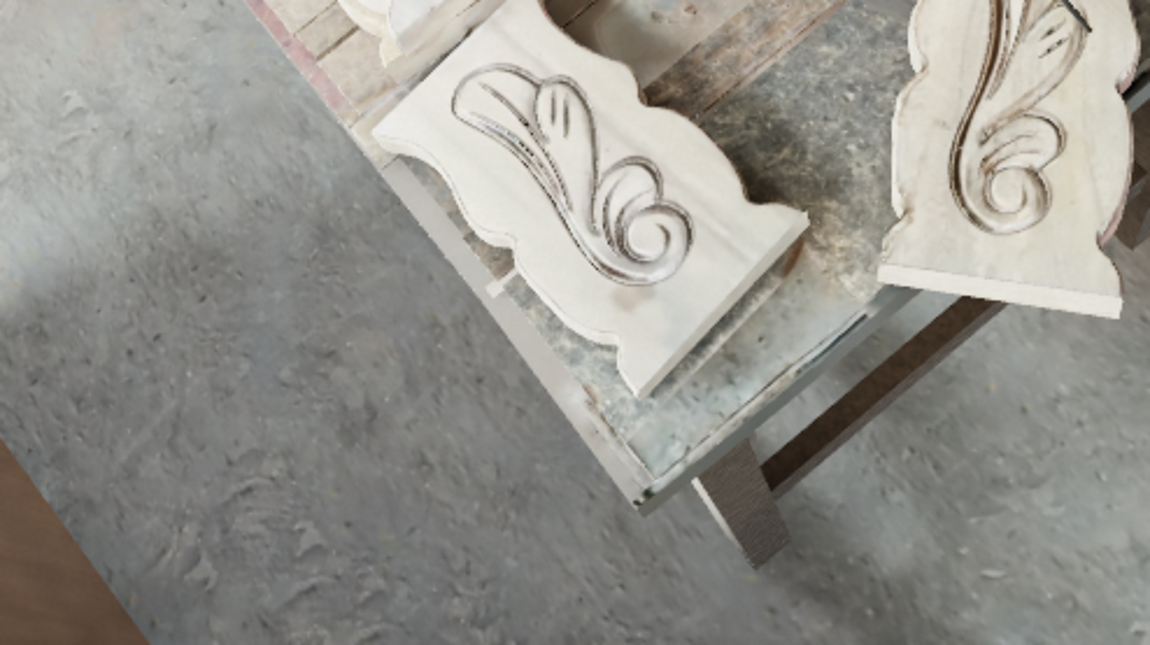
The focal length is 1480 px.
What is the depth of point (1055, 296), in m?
1.101
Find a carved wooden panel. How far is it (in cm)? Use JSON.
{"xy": [583, 173], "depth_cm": 121.5}
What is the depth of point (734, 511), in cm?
153.9
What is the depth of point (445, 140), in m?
1.259
